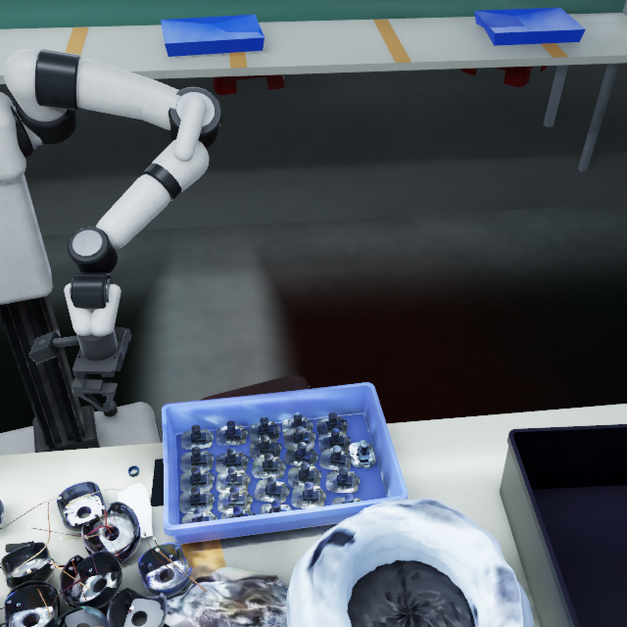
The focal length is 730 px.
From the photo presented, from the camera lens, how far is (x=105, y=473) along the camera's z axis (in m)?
1.28

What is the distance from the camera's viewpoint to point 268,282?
289.3 cm

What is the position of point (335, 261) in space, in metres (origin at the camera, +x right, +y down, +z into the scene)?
(0.090, -0.215, 3.007)

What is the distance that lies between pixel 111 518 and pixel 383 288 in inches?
73.44

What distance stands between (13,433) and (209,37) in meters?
1.59

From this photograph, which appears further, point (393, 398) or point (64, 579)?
point (393, 398)

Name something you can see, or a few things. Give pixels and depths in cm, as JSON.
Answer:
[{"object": "blue crate", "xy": [390, 479], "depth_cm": 124.2}, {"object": "black housing", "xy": [95, 593], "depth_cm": 107.2}]

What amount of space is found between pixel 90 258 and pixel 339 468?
553 millimetres

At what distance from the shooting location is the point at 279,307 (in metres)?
2.78

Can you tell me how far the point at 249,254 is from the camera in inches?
119.41

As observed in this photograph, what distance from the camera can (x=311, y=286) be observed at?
2879 mm

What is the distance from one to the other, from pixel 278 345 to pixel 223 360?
0.20 meters

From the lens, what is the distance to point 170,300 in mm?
2802

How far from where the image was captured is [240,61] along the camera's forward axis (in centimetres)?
265.9

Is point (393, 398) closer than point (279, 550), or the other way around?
point (279, 550)

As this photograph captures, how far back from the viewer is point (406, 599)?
1066 mm

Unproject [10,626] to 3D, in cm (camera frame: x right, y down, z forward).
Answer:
(-42.6, 44.0, 103.0)

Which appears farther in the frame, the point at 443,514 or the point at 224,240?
the point at 224,240
